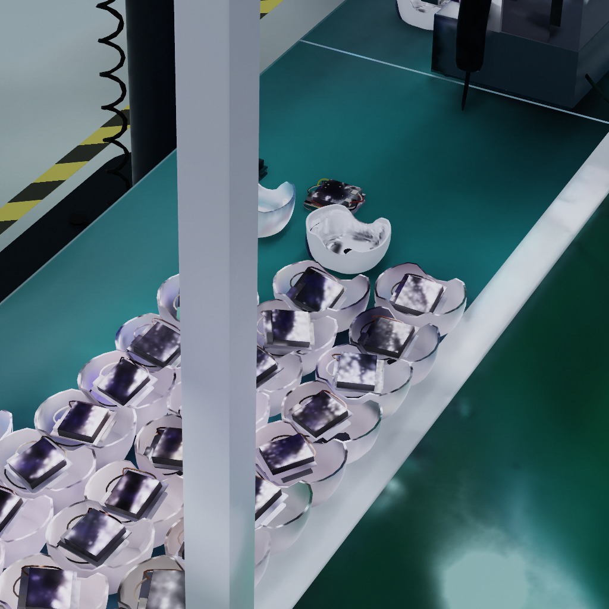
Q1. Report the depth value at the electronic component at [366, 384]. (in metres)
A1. 1.80 metres.

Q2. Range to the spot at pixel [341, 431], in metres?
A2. 1.79 metres.

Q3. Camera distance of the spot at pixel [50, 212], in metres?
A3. 3.00 metres.

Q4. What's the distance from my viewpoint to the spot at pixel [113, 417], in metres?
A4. 1.75 metres.

